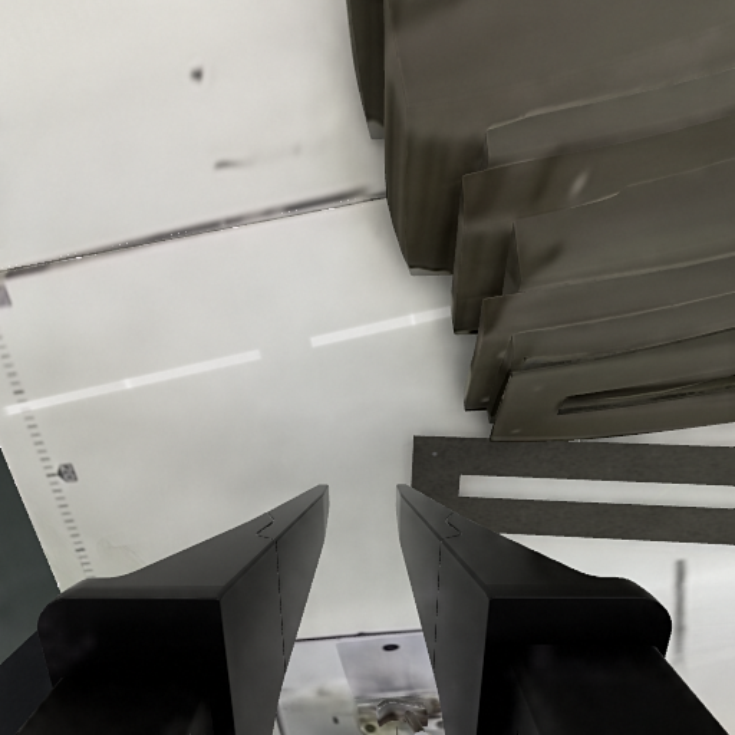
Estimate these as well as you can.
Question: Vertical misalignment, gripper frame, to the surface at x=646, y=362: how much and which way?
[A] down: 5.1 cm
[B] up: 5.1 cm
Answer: B

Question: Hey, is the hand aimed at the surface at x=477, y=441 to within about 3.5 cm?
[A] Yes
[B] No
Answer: B

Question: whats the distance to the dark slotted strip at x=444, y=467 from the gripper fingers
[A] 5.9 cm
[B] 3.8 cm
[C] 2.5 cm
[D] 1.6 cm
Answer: A

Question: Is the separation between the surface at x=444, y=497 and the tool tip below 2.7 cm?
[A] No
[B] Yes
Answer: A

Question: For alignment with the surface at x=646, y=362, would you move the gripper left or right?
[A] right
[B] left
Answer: A

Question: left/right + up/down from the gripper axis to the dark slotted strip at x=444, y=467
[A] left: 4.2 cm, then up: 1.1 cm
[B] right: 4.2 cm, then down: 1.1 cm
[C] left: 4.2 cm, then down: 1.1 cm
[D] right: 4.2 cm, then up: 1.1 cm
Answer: B

